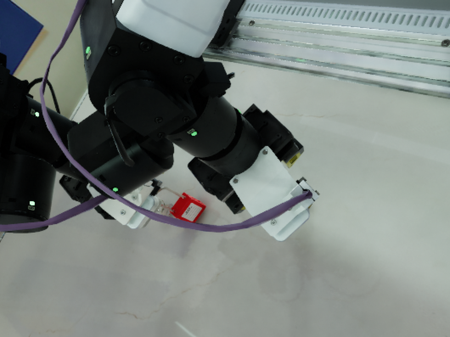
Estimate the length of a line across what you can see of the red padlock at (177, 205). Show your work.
Physical span ≈ 3.9 cm
Edges: (173, 214), (185, 192)
Span in the image = √((185 - 173)² + (214 - 192)²) = 25 px
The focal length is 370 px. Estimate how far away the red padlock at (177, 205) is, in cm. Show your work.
Depth = focal length × physical span / span in the image = 370 × 3.9 / 25 = 57.7 cm
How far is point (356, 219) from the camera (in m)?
0.497
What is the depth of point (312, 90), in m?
0.601
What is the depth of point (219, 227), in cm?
26.8
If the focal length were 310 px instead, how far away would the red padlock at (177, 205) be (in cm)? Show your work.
Depth = focal length × physical span / span in the image = 310 × 3.9 / 25 = 48.4 cm
